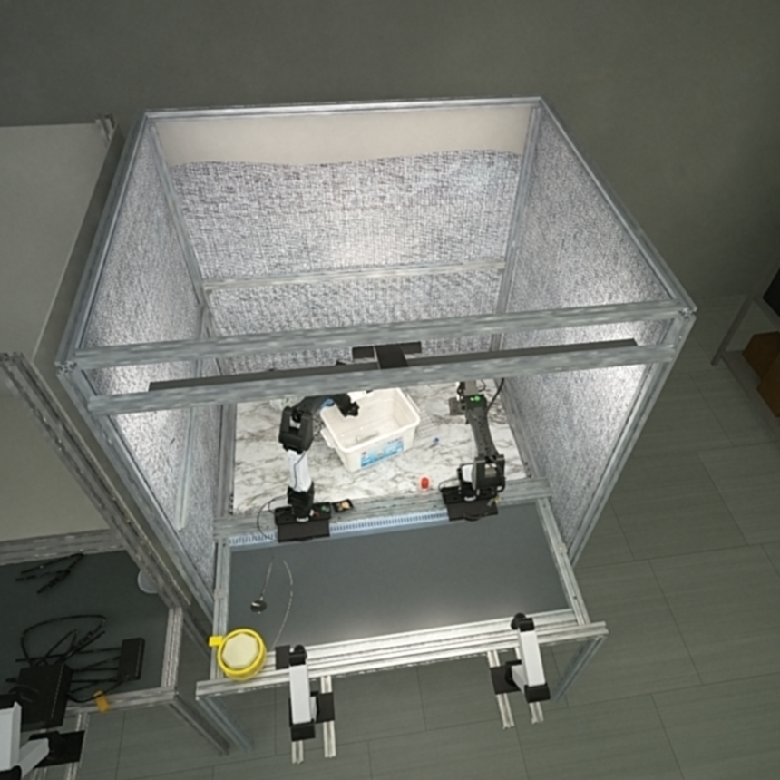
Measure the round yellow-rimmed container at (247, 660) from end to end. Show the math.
Physical size: about 14.6 cm
Opposite edges: (230, 633), (252, 677)
Size in the image = sqrt((252 - 230)^2 + (677 - 633)^2) = 49 px
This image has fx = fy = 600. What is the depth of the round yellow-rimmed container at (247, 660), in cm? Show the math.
Distance = focal length * physical size / size in the image = 600 * 14.6 / 49 = 178.8 cm
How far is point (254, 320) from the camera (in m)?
2.446
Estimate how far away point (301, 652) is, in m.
1.538
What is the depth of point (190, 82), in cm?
272.2
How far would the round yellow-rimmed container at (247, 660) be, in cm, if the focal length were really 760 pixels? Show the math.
Distance = focal length * physical size / size in the image = 760 * 14.6 / 49 = 226.4 cm
